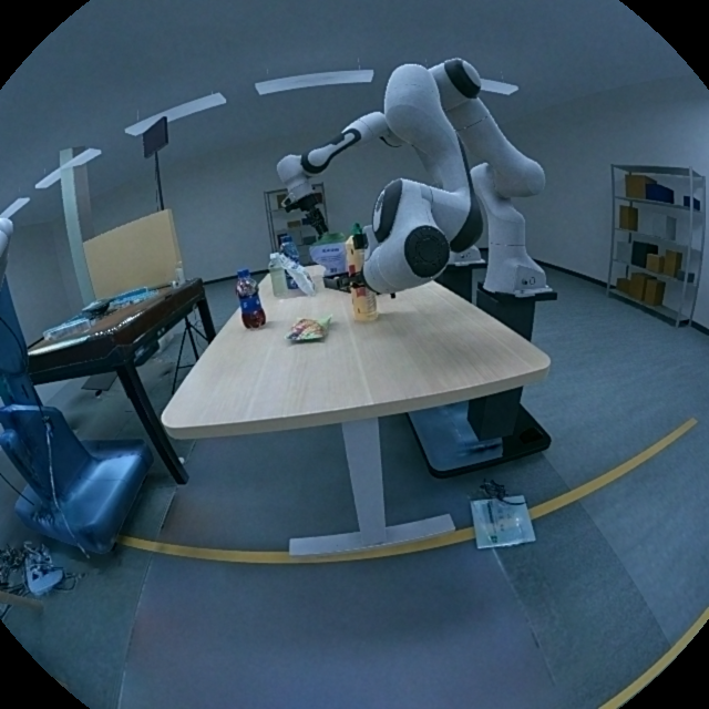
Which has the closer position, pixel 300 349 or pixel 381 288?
pixel 381 288

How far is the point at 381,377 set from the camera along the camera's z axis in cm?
48.5

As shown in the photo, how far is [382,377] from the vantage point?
1.591ft

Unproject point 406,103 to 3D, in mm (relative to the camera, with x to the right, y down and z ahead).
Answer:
(90, -441, 403)

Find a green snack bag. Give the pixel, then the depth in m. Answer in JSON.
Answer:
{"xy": [317, 327], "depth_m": 0.670}

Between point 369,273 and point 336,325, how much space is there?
0.238 metres

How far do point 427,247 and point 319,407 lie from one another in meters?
0.266

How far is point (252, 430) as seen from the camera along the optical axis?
1.374 feet

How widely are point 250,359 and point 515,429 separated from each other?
1175 millimetres

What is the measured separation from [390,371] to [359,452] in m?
0.281

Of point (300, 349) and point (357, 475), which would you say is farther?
point (357, 475)

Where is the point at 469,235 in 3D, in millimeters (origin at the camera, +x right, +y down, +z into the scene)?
(182, -189, 436)

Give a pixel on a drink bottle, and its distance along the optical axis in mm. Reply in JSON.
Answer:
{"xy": [245, 284], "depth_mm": 713}

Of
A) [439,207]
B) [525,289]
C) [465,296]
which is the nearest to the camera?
[439,207]

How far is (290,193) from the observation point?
1.013m

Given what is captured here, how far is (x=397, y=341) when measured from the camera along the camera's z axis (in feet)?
1.978

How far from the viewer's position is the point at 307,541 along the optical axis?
912 mm

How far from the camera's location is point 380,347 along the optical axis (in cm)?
58.7

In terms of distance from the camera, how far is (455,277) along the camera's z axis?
1.250 meters
